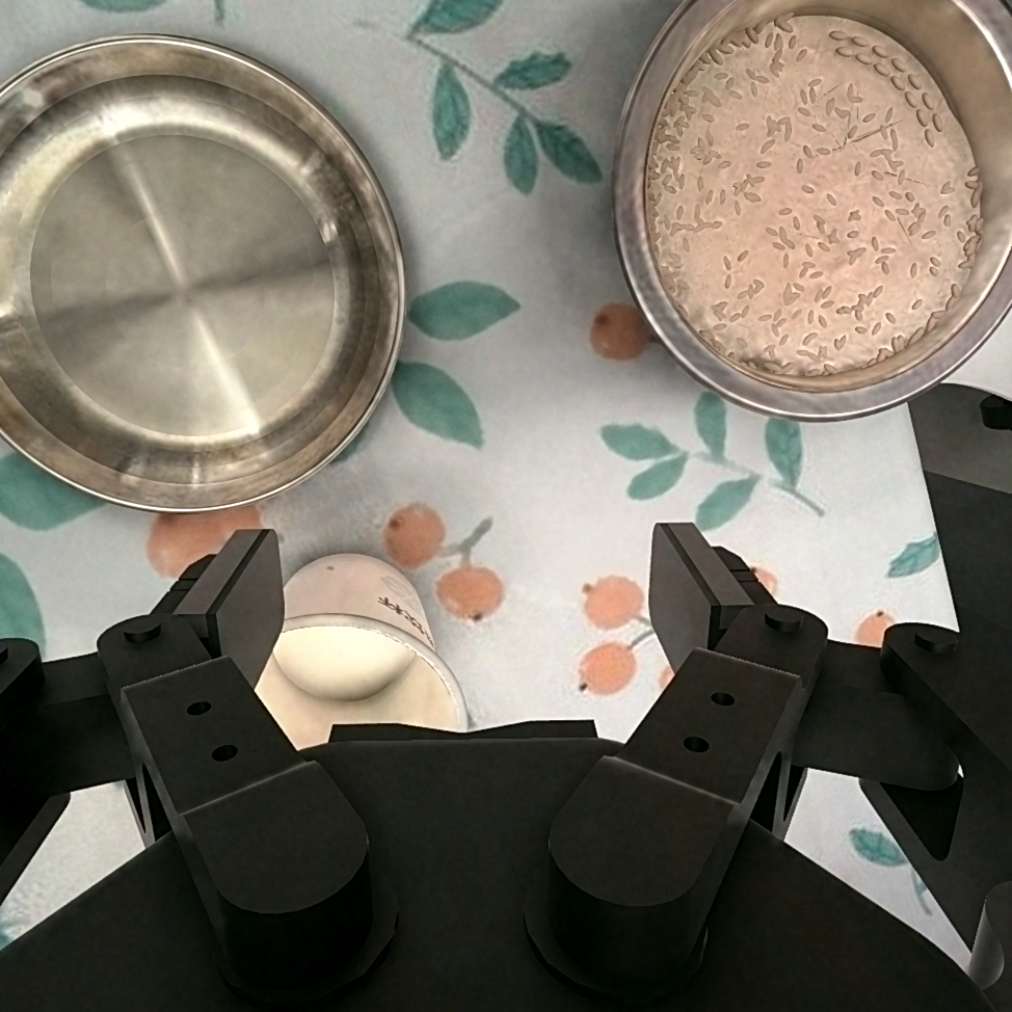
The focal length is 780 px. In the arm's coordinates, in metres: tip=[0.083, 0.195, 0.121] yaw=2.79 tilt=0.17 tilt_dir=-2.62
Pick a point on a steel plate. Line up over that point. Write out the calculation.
Steel plate: at (74, 325)
Where the gripper would land: (433, 466)
Offset right in the image ≈ -0.111 m
Offset up in the image ≈ 0.049 m
Image right, in the arm's axes = (cos(yaw), sin(yaw)) = (cos(2.79), sin(2.79)) = (-0.939, 0.344)
Image up, in the arm's axes = (-sin(yaw), cos(yaw)) = (-0.344, -0.939)
Move = offset right * image right + offset up * image up = -0.111 * (-0.939, 0.344) + 0.049 * (-0.344, -0.939) = (0.087, -0.084) m
New position = tip + move = (0.083, 0.195) + (0.087, -0.084) = (0.170, 0.111) m
Distance to move = sqrt(0.087^2 + (-0.084)^2) = 0.121 m
Lined up before moving (within 0.02 m)? 0.121 >= 0.02, so no
